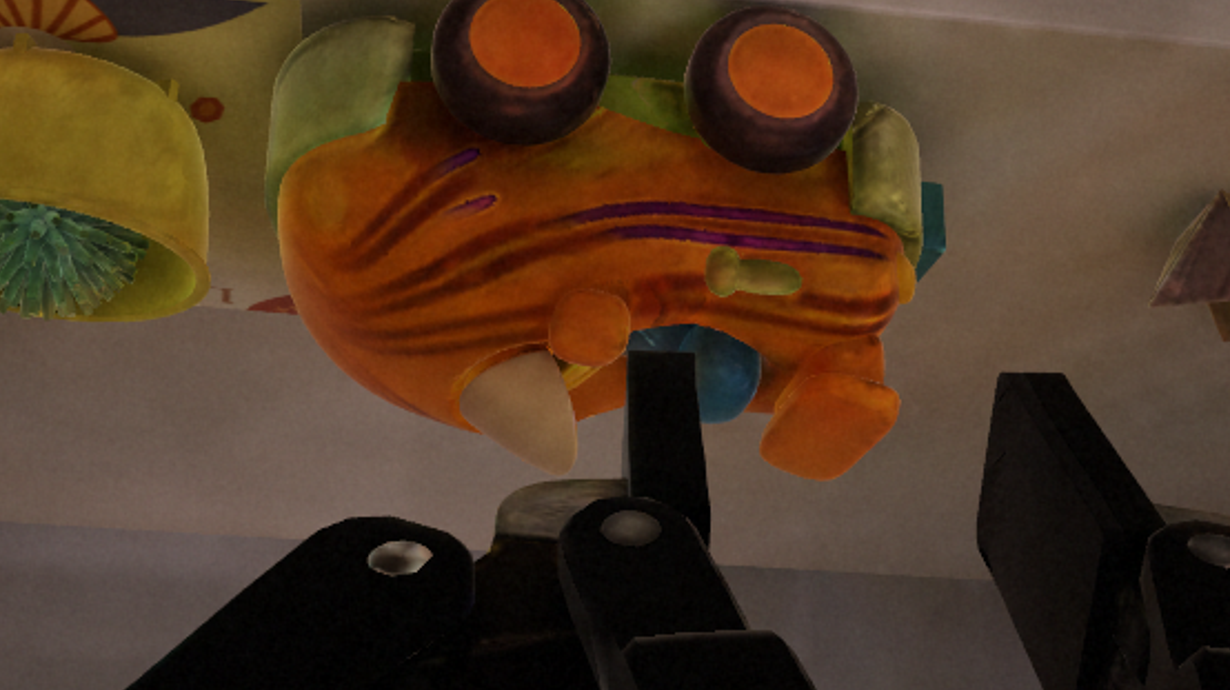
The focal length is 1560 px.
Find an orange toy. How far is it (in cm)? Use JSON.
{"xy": [689, 229], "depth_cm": 26.9}
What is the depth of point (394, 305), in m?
0.259
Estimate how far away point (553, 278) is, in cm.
25.5
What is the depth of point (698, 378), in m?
0.284
